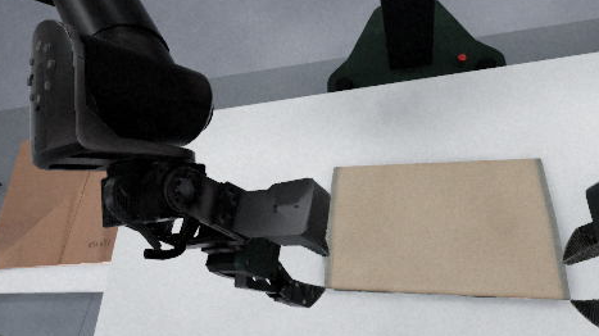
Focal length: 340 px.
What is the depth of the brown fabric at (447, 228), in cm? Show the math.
Real span ~ 20.7 cm
Endpoints: (447, 161), (447, 294)
Apparent span = 294 - 161 = 133 px
Depth = focal length * real span / apparent span = 340 * 20.7 / 133 = 52.9 cm
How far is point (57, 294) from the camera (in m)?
1.581
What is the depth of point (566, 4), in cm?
152.3
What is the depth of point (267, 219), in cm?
27.2
